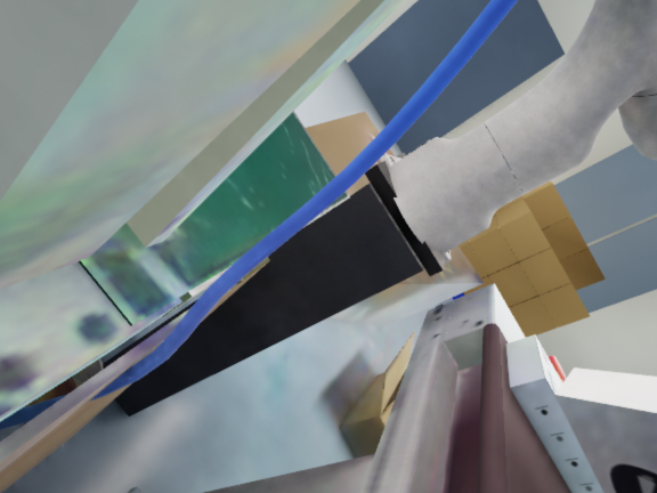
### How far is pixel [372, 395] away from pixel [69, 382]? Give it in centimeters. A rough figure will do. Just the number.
135

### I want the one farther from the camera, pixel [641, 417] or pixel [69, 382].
pixel [69, 382]

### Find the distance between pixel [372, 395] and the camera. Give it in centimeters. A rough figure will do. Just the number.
150

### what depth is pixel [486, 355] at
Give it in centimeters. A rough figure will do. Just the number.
34

